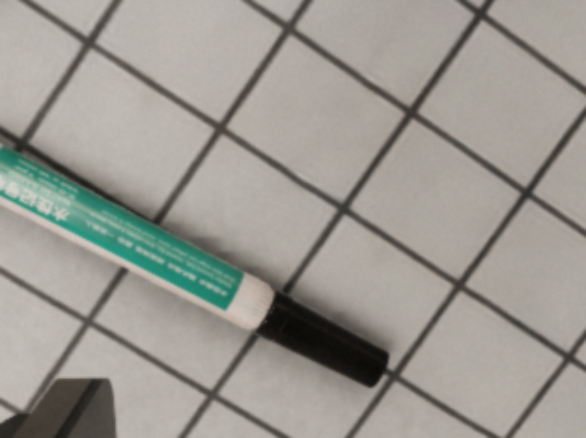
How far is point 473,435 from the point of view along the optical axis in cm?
37.7

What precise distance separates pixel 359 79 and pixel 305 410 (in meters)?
0.11

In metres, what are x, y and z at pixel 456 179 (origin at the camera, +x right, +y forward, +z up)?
(0.054, 0.356, 0.013)

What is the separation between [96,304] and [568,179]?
0.528 ft

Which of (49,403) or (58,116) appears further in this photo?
(58,116)

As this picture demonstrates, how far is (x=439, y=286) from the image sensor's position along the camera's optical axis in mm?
364

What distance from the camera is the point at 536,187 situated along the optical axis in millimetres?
358

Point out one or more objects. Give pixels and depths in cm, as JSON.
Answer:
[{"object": "black marker cap", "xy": [286, 319], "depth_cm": 34.8}, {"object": "green marker", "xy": [62, 202], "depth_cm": 33.5}]

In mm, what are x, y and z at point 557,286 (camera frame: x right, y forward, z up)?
(90, 366, -23)

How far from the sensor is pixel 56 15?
338 millimetres

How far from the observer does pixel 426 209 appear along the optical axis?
1.173ft

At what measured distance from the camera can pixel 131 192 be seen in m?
0.35

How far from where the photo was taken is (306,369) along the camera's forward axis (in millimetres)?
368

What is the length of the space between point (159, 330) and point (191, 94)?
7.9cm

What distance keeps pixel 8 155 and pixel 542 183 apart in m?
0.17

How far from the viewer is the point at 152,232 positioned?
0.34 metres

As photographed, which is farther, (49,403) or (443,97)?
(443,97)
